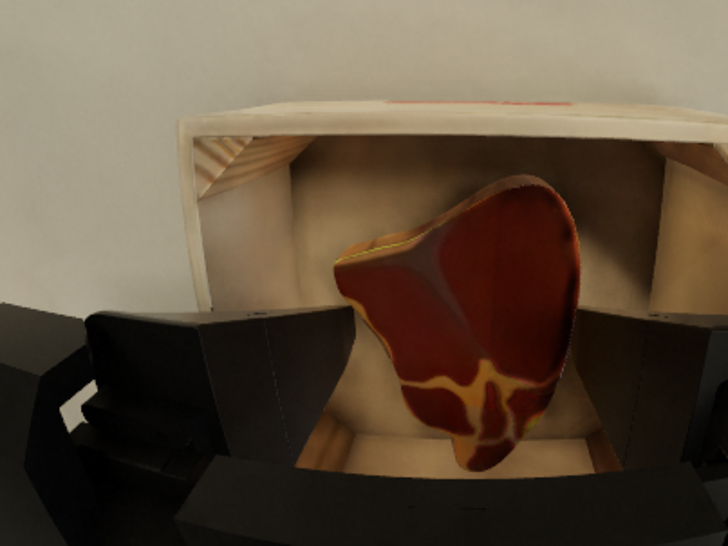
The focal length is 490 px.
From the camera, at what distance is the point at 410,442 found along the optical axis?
18.8cm

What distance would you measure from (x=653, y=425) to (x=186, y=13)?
186 millimetres

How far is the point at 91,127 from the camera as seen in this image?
17.8cm

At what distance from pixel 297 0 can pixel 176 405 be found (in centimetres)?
12.8

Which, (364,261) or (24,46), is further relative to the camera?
(24,46)

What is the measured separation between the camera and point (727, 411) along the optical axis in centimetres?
5.7

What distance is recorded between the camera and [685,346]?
0.216 ft

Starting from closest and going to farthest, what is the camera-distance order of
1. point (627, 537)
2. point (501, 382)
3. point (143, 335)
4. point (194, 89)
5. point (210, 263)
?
point (627, 537) → point (143, 335) → point (210, 263) → point (501, 382) → point (194, 89)

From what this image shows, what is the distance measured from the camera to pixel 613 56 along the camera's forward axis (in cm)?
12.8

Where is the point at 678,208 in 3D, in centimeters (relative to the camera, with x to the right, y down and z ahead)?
(9.3, -1.7, 12.3)

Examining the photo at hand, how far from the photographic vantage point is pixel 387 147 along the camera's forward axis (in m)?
0.150

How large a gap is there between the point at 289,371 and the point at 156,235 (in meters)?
0.112

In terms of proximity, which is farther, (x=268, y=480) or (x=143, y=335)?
(x=143, y=335)

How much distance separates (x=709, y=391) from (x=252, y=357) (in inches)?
3.12

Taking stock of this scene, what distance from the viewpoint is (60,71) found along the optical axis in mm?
173

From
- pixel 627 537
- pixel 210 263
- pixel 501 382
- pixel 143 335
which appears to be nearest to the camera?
pixel 627 537

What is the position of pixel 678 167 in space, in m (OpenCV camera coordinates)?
(0.093, -0.030, 0.122)

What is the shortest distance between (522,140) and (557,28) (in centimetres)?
3.8

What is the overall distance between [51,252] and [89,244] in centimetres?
3.0

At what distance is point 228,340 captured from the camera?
0.084 meters

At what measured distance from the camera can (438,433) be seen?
0.614 feet

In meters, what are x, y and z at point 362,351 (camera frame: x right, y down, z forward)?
(-0.001, 0.029, 0.179)
